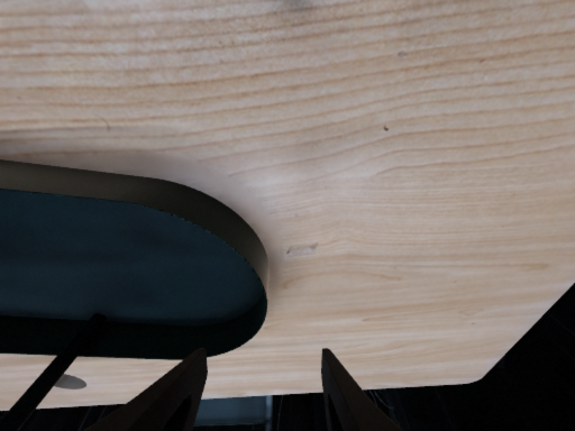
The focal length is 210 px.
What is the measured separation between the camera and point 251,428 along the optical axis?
1454 mm

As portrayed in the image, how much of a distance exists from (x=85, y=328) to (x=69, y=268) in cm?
5.8

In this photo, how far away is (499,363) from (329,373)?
4.155 ft

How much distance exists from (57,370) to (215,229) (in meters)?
0.171

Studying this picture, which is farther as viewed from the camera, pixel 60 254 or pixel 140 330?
pixel 140 330

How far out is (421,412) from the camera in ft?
3.090

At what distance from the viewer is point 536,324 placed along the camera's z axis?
94.2cm

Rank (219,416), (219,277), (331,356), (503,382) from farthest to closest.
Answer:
(219,416)
(503,382)
(219,277)
(331,356)

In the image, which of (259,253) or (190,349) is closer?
(259,253)

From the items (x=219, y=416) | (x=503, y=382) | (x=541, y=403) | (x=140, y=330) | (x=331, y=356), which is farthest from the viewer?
(x=219, y=416)

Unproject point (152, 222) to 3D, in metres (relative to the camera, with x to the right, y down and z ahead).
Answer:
(-0.089, 0.005, 0.135)

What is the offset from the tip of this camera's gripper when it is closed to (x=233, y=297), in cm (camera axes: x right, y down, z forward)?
(-3.7, 0.8, 8.7)

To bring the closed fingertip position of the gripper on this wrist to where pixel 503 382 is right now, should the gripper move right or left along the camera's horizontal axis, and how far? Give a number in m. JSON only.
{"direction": "right", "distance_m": 0.856}

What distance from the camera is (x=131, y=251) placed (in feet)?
0.485

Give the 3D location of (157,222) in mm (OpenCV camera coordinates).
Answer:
(-85, 5, 135)

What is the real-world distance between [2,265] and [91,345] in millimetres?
89

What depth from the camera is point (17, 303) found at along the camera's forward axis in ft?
0.579

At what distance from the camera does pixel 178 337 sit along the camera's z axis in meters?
0.190

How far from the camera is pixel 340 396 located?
0.060 m

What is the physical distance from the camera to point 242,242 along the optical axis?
120 mm

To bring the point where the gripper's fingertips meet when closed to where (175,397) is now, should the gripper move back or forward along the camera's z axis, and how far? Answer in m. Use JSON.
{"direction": "back", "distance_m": 0.025}

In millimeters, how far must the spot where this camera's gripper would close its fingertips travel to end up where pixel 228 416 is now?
1539

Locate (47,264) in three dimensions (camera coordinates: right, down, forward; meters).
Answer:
(-0.178, 0.036, 0.153)

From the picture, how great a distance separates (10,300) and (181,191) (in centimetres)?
20.2

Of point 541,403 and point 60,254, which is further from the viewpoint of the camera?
point 541,403

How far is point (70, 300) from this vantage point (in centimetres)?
17.5

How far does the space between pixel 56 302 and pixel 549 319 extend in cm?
157.7
